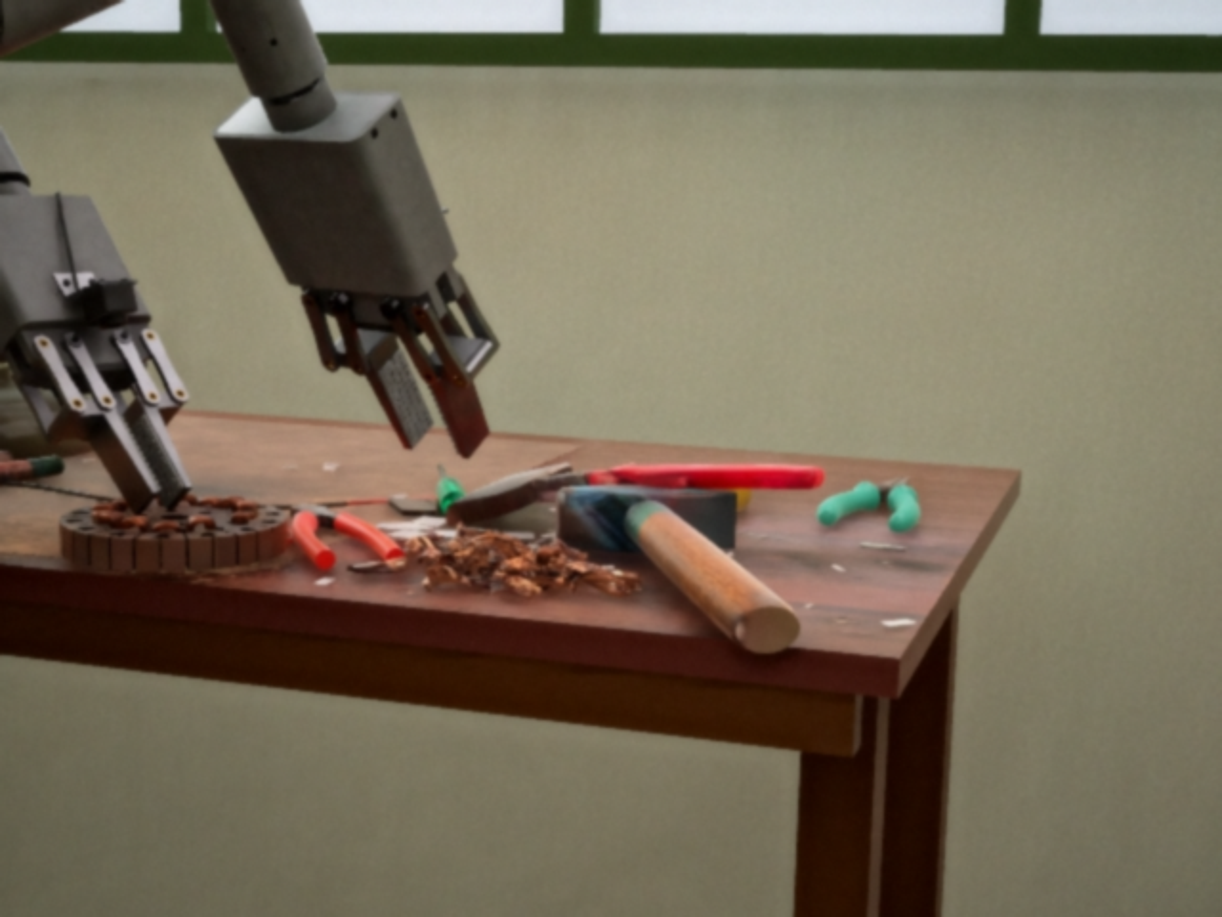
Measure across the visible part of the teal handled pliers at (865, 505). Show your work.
Real size ≈ 6.7 cm
Edge pixels: (819, 505), (918, 505)
Apparent size = 918 - 819 = 99 px
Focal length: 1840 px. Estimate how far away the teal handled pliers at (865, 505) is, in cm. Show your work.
Distance from the camera = focal length × real size / apparent size = 1840 × 6.7 / 99 = 124.5 cm
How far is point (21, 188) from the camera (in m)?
1.12
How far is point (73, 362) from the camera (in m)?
1.07
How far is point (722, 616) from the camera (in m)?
0.88
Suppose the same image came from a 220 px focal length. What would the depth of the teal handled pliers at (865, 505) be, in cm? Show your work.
Distance from the camera = focal length × real size / apparent size = 220 × 6.7 / 99 = 14.9 cm
